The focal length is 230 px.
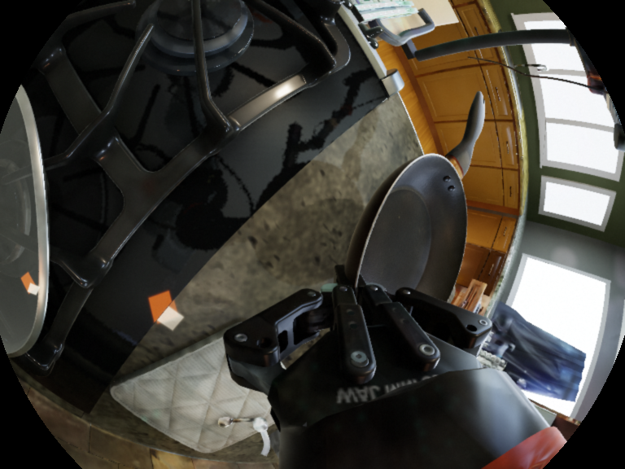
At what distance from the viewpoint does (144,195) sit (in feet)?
0.38

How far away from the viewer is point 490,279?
4.633 ft

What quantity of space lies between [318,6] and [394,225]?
0.22 m

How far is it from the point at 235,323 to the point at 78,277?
0.502 feet

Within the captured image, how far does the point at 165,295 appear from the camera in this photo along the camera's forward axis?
0.16 meters

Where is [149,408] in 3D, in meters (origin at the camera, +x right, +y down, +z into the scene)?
(-0.185, 0.196, 0.153)

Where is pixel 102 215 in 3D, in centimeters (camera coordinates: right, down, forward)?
(-16.0, -1.5, 11.9)

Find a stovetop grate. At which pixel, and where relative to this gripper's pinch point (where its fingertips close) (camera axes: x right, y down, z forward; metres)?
(130, 182), offset (-0.140, -0.065, -0.060)

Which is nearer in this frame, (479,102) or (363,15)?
(479,102)

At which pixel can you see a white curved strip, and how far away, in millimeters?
(261, 427), 218 millimeters

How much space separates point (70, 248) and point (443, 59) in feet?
6.61

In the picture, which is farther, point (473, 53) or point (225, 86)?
point (473, 53)

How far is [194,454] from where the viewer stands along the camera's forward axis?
7.99 inches

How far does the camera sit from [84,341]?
114 mm

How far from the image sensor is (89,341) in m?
0.12

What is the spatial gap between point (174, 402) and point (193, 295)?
14.4 cm

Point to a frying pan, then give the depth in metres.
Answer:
(397, 232), 0.208 metres

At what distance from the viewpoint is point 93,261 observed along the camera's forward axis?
98 mm

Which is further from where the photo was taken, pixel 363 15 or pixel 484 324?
pixel 363 15

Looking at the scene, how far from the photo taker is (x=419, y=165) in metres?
0.18
